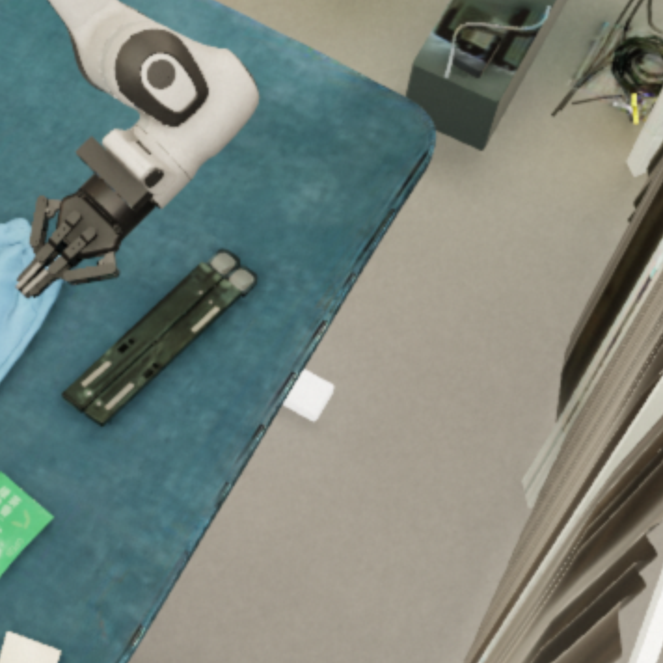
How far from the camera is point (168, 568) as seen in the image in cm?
215.5

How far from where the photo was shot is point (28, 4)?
2.438m

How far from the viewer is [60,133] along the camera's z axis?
7.762ft

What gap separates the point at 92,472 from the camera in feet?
7.194

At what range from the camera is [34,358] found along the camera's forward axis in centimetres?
224.3

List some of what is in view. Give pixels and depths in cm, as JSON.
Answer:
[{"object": "folded stand", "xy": [215, 278], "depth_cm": 228.5}, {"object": "green packet", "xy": [8, 507], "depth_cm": 215.8}]

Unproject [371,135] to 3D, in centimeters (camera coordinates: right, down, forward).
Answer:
(5.2, -25.3, 239.9)

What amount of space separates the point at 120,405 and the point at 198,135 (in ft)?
1.195

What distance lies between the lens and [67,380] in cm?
223.5

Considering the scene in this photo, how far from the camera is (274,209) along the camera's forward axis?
7.699ft

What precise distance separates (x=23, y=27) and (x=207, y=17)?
0.243 m

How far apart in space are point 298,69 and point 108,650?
0.799 meters

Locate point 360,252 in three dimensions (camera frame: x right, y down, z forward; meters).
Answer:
(0.036, -0.099, 2.332)

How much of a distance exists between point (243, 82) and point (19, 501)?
554 mm

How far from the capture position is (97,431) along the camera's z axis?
221.3 centimetres
